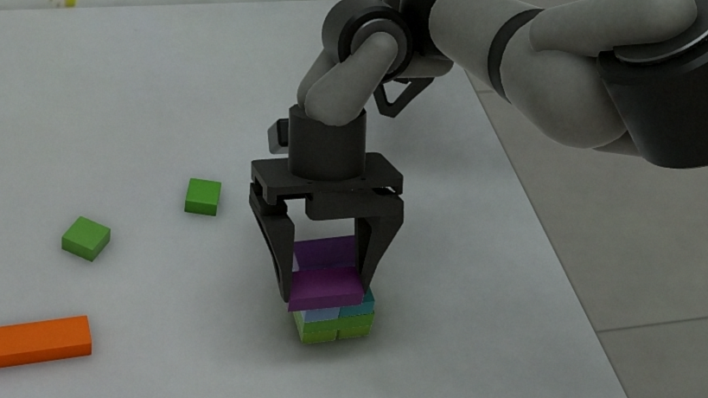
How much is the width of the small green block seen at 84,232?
0.033m
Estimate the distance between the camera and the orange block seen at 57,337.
0.962m
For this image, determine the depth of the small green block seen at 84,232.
1.047m
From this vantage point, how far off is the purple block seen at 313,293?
0.953m
